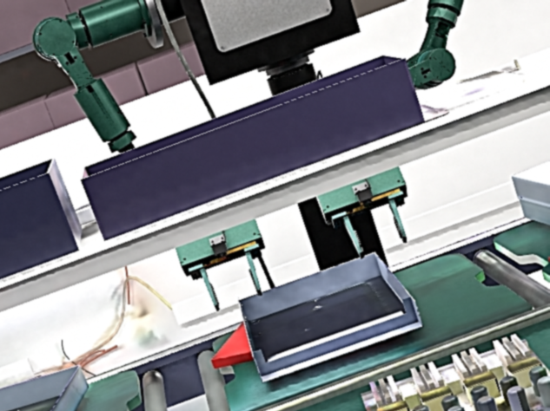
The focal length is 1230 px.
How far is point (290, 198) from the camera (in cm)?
163.5
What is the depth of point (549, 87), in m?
1.625
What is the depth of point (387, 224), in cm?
377.7
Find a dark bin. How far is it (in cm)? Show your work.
Location: (287, 125)
Endpoints: (90, 205), (413, 84)
Size in pixels = √((413 - 90)² + (205 - 84)²) = 345 px
Real size ≈ 45.4 cm
Distance from the camera = focal length · real size / size in pixels = 1230 · 45.4 / 345 = 161.9 cm
